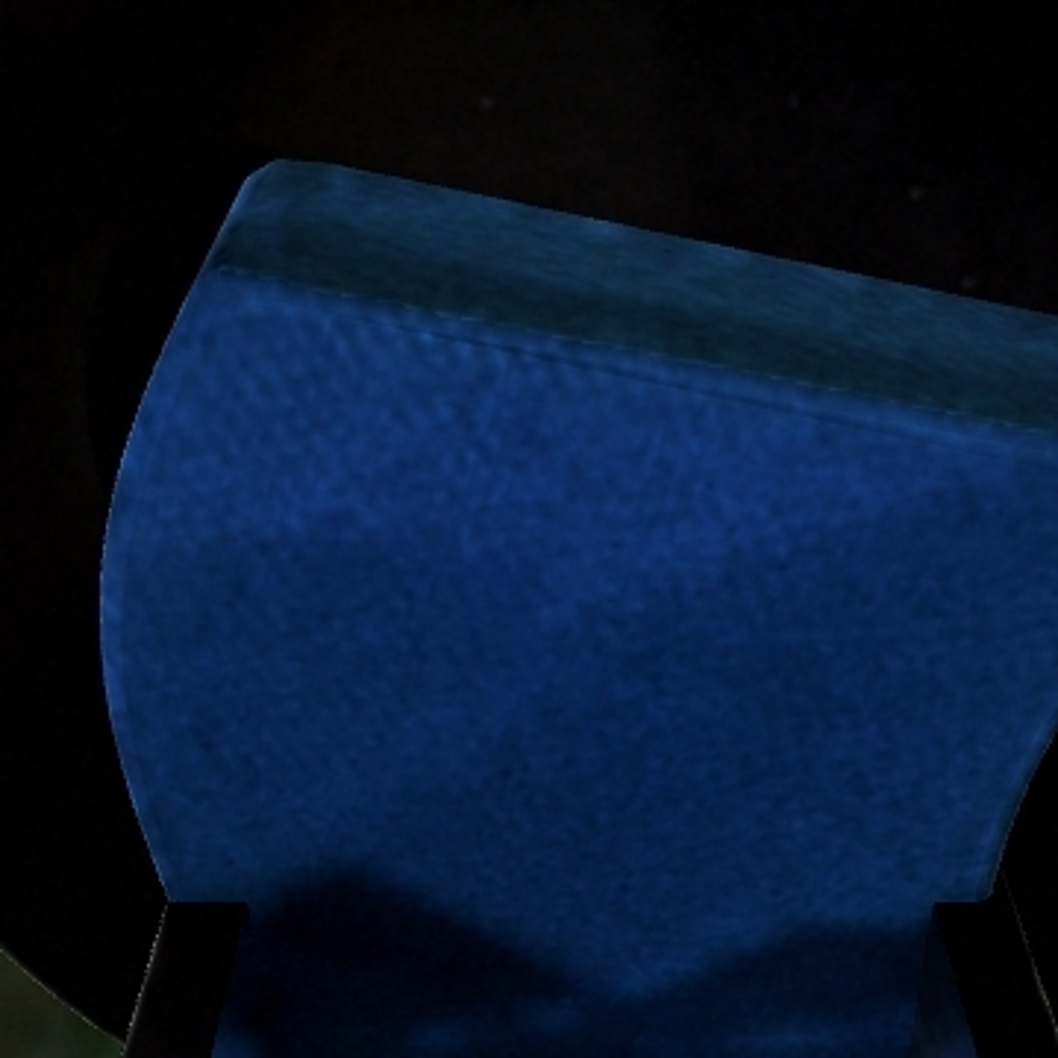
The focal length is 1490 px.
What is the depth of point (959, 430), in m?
0.085
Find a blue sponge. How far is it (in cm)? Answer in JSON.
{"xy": [459, 650], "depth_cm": 9.4}
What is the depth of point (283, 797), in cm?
10.2
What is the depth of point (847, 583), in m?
0.091
